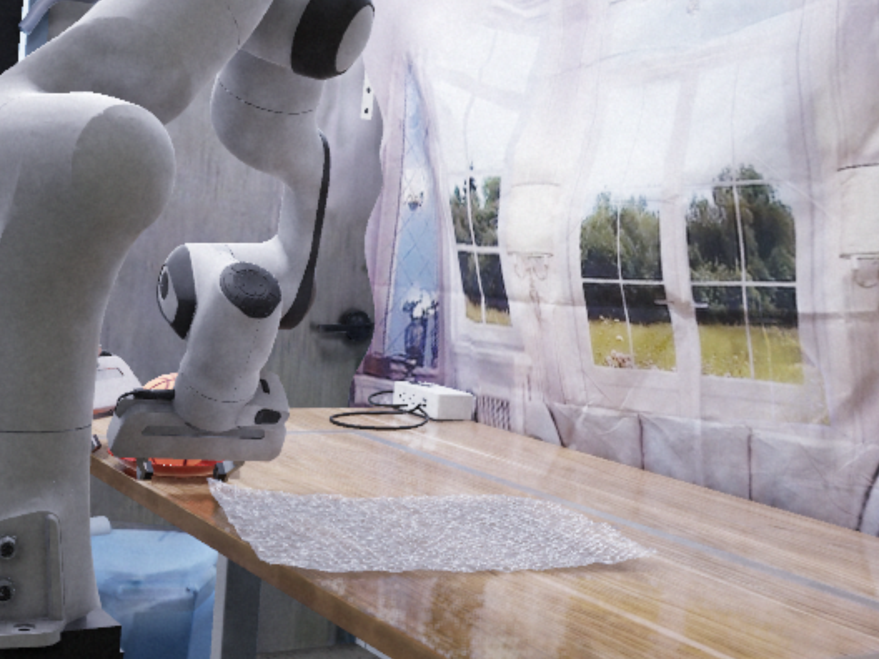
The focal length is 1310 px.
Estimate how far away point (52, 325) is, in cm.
94.2
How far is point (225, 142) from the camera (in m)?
1.35
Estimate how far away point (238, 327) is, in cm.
135.5
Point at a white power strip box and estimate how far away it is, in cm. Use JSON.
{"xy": [448, 406], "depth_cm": 217.4}
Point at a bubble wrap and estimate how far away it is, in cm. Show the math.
Location: (465, 533)
Endpoints: (229, 522), (644, 546)
Apparent size = sqrt((644 - 229)^2 + (546 - 522)^2) = 416 px
Real size: about 42.4 cm
Distance from the camera = focal length * real size / apparent size = 1310 * 42.4 / 416 = 133.5 cm
